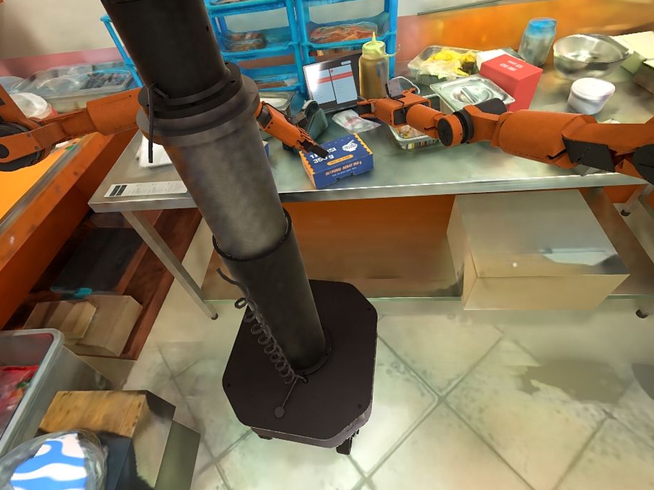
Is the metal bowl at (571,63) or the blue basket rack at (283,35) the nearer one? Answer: metal bowl
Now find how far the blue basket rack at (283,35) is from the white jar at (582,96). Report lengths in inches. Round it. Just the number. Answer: 38
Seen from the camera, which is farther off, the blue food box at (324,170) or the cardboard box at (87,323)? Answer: cardboard box
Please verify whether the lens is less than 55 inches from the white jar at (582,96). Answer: yes
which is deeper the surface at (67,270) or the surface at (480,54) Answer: surface at (67,270)
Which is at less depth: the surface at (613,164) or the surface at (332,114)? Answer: surface at (613,164)
